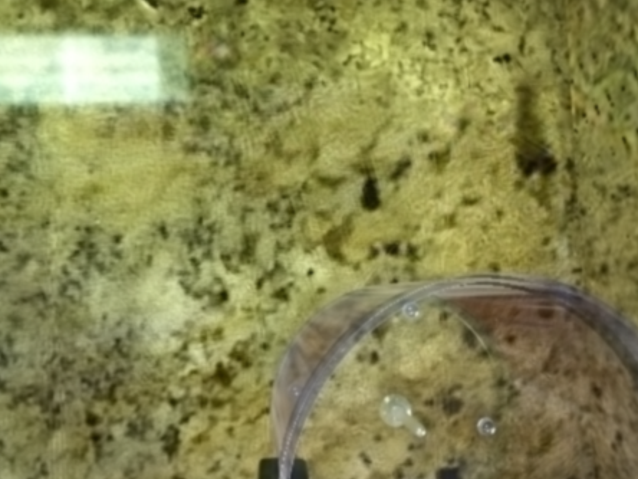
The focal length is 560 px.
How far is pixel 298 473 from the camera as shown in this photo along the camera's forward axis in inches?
6.48

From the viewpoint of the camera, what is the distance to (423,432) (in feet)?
0.783

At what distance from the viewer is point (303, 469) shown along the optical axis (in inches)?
6.61

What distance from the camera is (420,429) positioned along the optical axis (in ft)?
0.783

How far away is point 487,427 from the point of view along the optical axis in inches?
10.87
